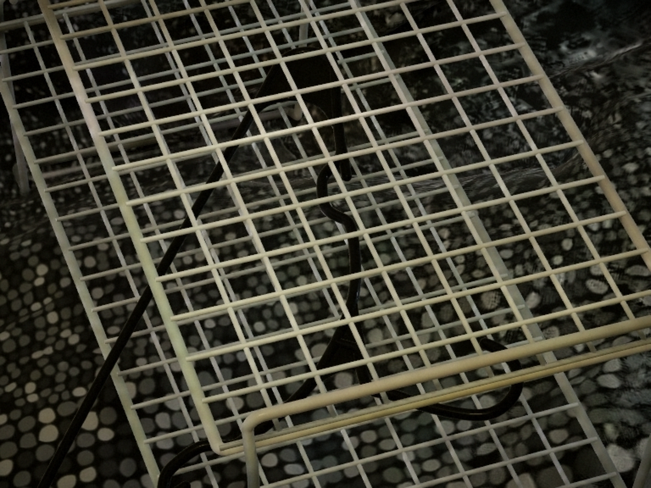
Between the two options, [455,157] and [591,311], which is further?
[455,157]

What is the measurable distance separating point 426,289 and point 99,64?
0.41 metres

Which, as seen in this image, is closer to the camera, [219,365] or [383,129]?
[219,365]

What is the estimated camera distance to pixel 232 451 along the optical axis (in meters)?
1.19

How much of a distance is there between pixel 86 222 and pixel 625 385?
0.40 meters

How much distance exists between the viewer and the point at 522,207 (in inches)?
68.72

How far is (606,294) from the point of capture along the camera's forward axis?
1706 millimetres

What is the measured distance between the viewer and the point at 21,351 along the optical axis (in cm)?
167.8

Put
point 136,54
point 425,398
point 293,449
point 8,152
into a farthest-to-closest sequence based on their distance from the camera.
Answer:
point 8,152 > point 293,449 > point 136,54 > point 425,398

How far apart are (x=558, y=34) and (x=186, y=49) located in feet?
0.95

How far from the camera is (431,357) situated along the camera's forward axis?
167.2cm

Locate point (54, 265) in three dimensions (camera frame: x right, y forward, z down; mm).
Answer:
(-187, 1720, 15)

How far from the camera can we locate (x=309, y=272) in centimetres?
170.7

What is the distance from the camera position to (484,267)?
67.20 inches

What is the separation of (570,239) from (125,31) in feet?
1.18

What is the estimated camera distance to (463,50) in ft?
6.16

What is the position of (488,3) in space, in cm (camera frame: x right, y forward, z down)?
(12.4, 189.0, -18.2)
